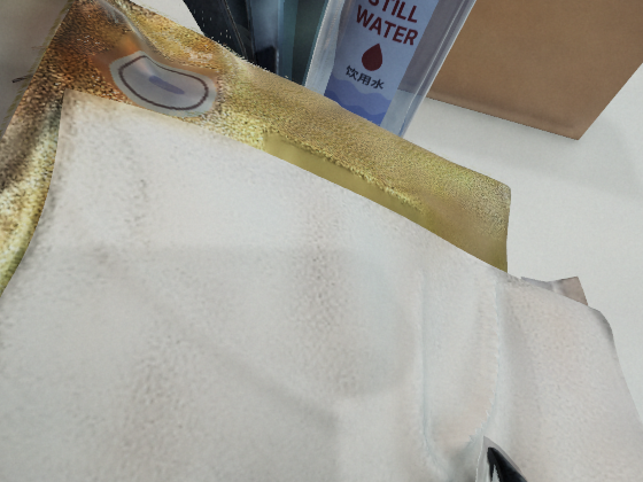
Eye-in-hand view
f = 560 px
Query: camera-to-spot at pixel x=612, y=434 minus camera-to-spot at pixel x=101, y=266, in cm? No need to be exact. Tell me briefly.
Result: The spot at pixel x=612, y=434 sits 3 centimetres further back.
Query: Which of the spot at pixel x=129, y=85 or the spot at pixel x=274, y=85 is the shorter distance from the camera? Tell me briefly.
Result: The spot at pixel x=129, y=85 is in front.
Query: Compare the spot at pixel x=100, y=468 with the spot at pixel x=470, y=234: which one is closer to the camera? Tell me briefly.
Result: The spot at pixel x=100, y=468 is closer to the camera.
Query: From the camera, how far is the spot at pixel x=326, y=441, in cm? No need to be exact. Tell me briefly.
Result: 10 centimetres.
